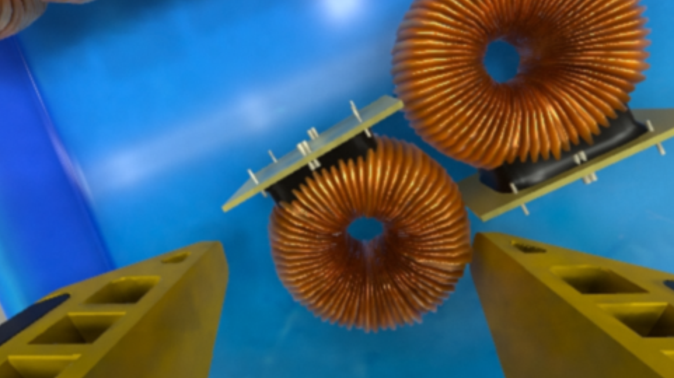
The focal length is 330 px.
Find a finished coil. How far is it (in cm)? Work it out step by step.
Position in the image: (311, 200)
Edges: (302, 141), (421, 319)
Apparent size = sqrt((421 - 302)^2 + (319 - 141)^2) = 214 px
Real size ≈ 5.7 cm
Depth = focal length * real size / apparent size = 330 * 5.7 / 214 = 8.8 cm
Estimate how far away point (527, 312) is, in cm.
6.7
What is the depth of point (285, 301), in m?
0.12
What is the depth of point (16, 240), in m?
0.10
